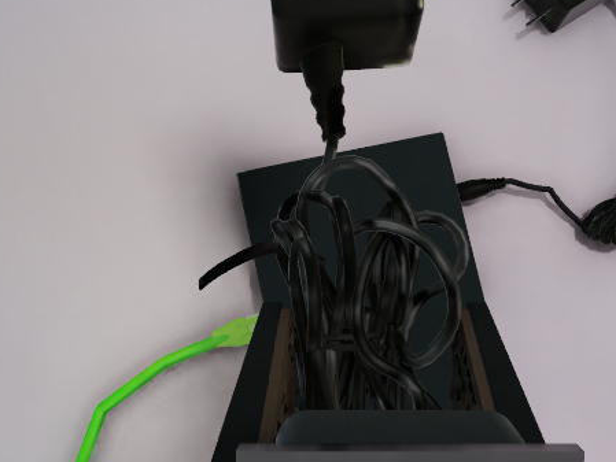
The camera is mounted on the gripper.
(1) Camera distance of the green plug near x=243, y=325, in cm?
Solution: 33.4 centimetres
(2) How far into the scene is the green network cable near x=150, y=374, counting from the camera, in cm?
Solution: 33.3 centimetres
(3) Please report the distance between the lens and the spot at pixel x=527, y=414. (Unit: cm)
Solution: 12.2 centimetres
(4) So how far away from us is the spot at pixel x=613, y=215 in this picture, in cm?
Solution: 35.1 centimetres
